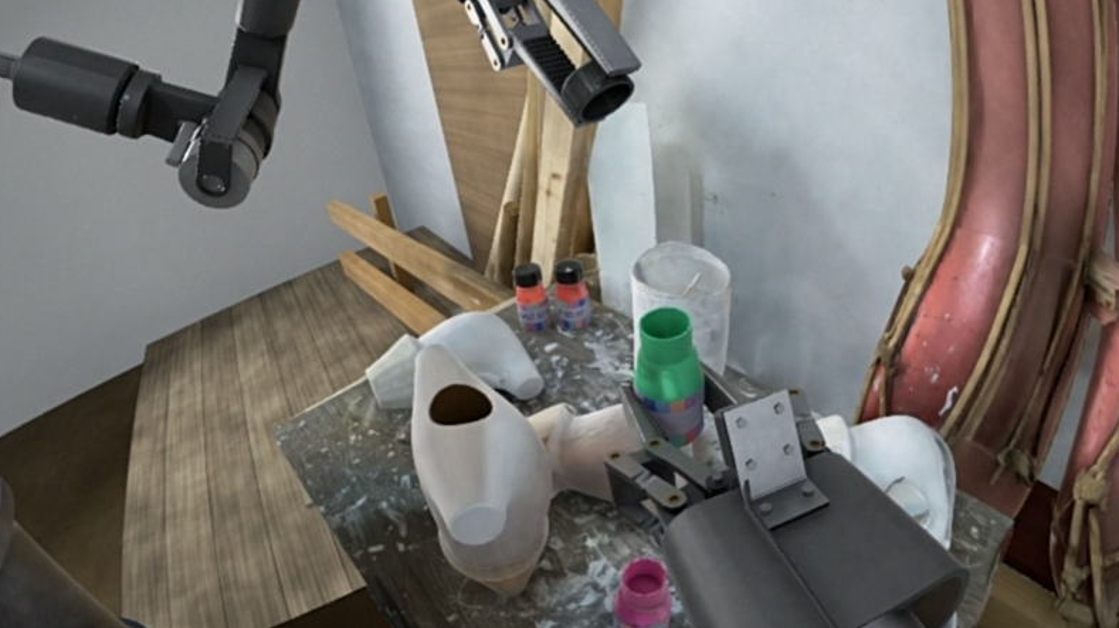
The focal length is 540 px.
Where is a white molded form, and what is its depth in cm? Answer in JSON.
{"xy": [475, 445], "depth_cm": 28.6}
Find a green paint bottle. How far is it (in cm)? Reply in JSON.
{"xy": [671, 382], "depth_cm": 26.9}
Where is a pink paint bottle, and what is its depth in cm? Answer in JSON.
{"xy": [650, 604], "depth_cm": 29.8}
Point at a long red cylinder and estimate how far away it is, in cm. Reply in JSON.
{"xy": [999, 234], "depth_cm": 33.2}
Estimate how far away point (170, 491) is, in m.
1.22
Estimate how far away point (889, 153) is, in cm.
54.4
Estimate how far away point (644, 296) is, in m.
0.47
